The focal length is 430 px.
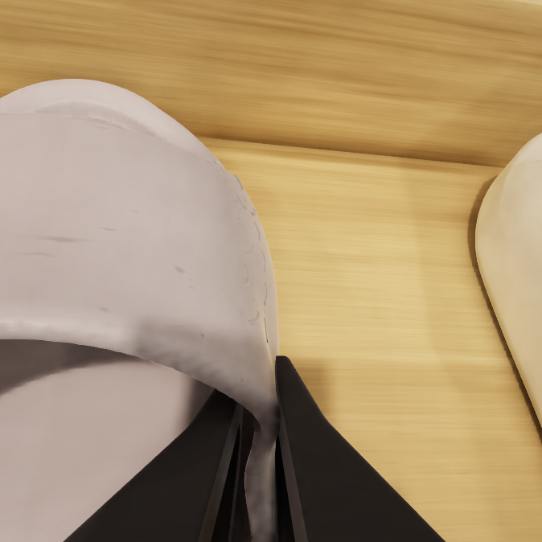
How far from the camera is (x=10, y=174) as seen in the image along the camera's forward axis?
0.092 meters

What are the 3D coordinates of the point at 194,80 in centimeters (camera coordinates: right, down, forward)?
(-3.3, -8.1, 18.4)

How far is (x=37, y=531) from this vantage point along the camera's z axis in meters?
0.100

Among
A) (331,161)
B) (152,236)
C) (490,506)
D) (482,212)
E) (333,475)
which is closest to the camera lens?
(333,475)

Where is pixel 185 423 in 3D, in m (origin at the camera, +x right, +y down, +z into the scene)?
(-0.023, 0.041, 0.116)

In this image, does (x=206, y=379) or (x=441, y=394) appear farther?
(x=441, y=394)

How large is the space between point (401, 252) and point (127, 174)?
0.129m

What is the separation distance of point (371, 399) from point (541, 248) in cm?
8.1

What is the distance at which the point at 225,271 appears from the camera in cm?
9.7

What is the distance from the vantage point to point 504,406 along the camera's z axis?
161mm

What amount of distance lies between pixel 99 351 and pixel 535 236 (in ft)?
0.505

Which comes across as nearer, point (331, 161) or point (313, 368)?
point (313, 368)

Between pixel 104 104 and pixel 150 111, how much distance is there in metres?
0.016

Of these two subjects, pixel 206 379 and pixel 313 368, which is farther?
pixel 313 368

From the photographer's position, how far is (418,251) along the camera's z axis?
19.4cm

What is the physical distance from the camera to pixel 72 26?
0.535ft

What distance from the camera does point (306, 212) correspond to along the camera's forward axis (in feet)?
0.640

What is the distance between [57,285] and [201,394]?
2.47 inches

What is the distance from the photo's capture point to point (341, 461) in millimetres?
65

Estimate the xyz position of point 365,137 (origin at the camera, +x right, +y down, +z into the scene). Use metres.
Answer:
(0.047, -0.066, 0.214)

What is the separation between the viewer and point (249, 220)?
12.5 cm

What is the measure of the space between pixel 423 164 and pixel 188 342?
7.49 inches

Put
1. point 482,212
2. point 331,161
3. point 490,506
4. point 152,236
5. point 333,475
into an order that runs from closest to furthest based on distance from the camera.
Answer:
point 333,475 → point 152,236 → point 490,506 → point 482,212 → point 331,161
